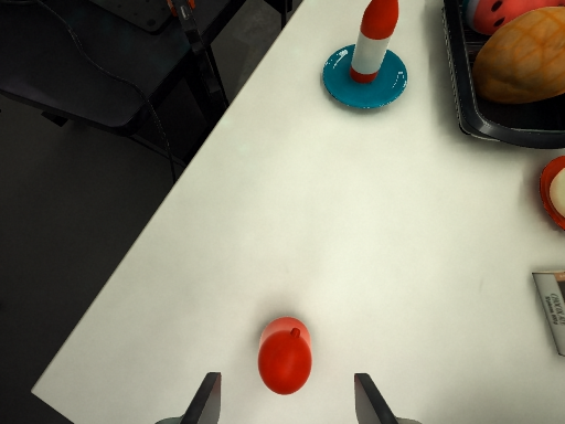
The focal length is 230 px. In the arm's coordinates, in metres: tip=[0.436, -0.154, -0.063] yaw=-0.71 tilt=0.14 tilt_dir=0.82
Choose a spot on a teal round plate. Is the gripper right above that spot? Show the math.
Teal round plate: pixel (337, 86)
Spot straight below the gripper: (285, 358)
Gap right in the picture ≈ 0.064 m
Gap up in the picture ≈ 0.272 m
Picture right, in the arm's axes = (cos(yaw), sin(yaw)) = (cos(-0.71), sin(-0.71)) = (0.758, -0.652)
Picture up, in the arm's axes = (-sin(yaw), cos(yaw)) = (0.652, 0.758)
Move = gap right · picture right + gap up · picture up = 0.064 · (0.758, -0.652) + 0.272 · (0.652, 0.758) = (0.226, 0.164) m
Target = tip + move = (0.436, -0.154) + (0.226, 0.164) = (0.662, 0.010) m
Distance to move = √(0.226² + 0.164²) = 0.279 m
Lined up (within 0.02 m)? 0.279 ≥ 0.02, so no
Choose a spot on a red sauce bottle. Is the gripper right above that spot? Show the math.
Red sauce bottle: pixel (371, 31)
Spot straight below the gripper: (285, 358)
Gap right in the picture ≈ 0.084 m
Gap up in the picture ≈ 0.282 m
Picture right, in the arm's axes = (cos(yaw), sin(yaw)) = (cos(-0.71), sin(-0.71)) = (0.758, -0.652)
Picture up, in the arm's axes = (-sin(yaw), cos(yaw)) = (0.652, 0.758)
Move = gap right · picture right + gap up · picture up = 0.084 · (0.758, -0.652) + 0.282 · (0.652, 0.758) = (0.248, 0.159) m
Target = tip + move = (0.436, -0.154) + (0.248, 0.159) = (0.684, 0.005) m
Distance to move = √(0.248² + 0.159²) = 0.295 m
Lined up (within 0.02 m)? 0.295 ≥ 0.02, so no
